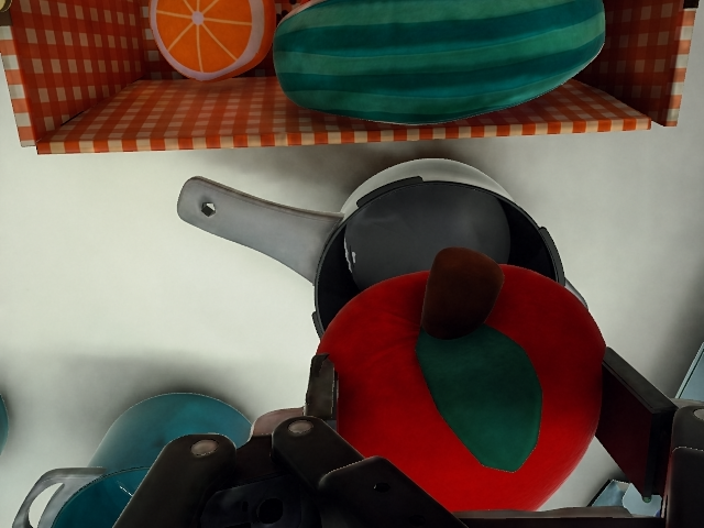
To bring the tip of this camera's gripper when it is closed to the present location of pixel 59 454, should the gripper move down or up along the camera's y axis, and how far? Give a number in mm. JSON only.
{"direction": "down", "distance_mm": 93}

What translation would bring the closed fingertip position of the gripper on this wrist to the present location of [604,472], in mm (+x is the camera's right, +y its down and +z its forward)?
(153, 120, 254)

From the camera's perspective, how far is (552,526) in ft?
0.305

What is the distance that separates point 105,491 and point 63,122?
0.824ft

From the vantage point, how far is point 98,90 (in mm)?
261

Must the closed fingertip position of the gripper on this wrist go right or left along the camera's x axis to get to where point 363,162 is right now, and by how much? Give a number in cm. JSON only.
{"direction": "left", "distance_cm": 2.3}

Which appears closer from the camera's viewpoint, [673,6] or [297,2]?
[673,6]

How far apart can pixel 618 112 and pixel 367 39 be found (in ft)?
0.376

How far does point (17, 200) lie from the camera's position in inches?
12.90

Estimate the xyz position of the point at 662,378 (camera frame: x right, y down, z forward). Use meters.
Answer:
(0.214, 0.079, 0.404)

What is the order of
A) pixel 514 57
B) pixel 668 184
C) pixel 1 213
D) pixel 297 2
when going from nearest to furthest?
1. pixel 514 57
2. pixel 297 2
3. pixel 1 213
4. pixel 668 184

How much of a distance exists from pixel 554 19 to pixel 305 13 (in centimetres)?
9.1

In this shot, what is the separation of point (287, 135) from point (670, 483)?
179mm

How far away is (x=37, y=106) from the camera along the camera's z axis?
8.83 inches

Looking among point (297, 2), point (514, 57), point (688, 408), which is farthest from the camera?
point (297, 2)

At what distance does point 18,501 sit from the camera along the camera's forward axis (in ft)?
1.281

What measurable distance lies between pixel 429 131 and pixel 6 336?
283 mm

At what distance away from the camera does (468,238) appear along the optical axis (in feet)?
1.129

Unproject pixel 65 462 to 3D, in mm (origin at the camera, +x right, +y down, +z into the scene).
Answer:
(-188, 130, 384)

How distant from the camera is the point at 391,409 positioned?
0.139 meters

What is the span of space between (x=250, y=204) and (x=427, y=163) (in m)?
0.095

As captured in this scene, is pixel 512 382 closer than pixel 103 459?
Yes

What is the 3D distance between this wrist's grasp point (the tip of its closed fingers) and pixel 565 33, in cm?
12.5

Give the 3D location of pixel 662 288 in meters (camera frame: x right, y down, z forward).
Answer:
(0.202, 0.016, 0.382)

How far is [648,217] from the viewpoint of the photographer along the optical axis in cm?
36.5

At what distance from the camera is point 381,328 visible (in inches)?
6.08
